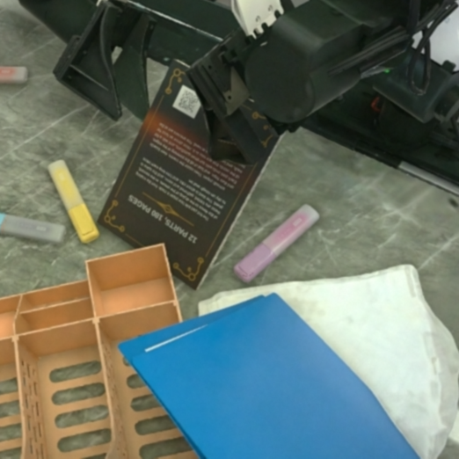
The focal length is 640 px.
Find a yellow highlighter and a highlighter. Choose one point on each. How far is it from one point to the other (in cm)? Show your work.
Yellow highlighter: pixel (62, 176), depth ≈ 79.3 cm
Highlighter: pixel (19, 226), depth ≈ 76.8 cm
Difference in the image plane ≈ 7.8 cm
Depth difference = 79.3 - 76.8 = 2.5 cm
Distance = √(difference in the image plane² + depth difference²) = √(7.8² + 2.5²) = 8.2 cm
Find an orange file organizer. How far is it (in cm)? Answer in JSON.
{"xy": [111, 292], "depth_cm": 72.9}
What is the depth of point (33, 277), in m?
0.752
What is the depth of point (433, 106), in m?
0.653
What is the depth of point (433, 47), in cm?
62.5
